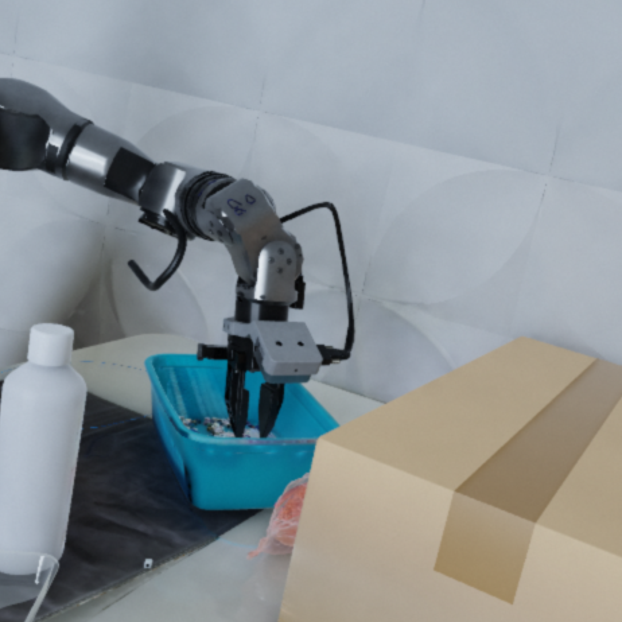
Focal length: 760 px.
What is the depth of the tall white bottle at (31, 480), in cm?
50.0
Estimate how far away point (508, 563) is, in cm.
41.7
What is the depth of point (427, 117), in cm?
94.3
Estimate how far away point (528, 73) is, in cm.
89.9
